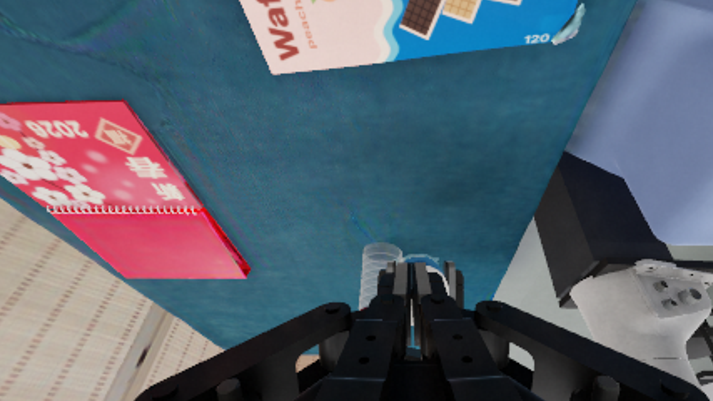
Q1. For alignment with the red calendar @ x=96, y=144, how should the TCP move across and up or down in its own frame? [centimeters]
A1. You'd move 33.1 cm left and 6.3 cm up.

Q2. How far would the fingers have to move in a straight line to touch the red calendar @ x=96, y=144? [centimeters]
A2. It's 40.1 cm.

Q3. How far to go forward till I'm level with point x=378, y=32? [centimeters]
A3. Roughly 11.7 cm ahead of the tips.

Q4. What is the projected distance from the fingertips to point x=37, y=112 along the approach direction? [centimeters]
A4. Around 19.5 cm to go.

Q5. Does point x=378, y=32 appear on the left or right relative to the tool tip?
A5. left

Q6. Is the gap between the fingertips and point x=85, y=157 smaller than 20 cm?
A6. No.

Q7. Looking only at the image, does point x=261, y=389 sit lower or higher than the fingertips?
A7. In the image, point x=261, y=389 appears lower than the fingertips.

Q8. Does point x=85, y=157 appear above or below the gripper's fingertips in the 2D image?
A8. Point x=85, y=157 appears above the gripper's fingertips in the 2D image.

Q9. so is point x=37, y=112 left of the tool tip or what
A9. Yes.

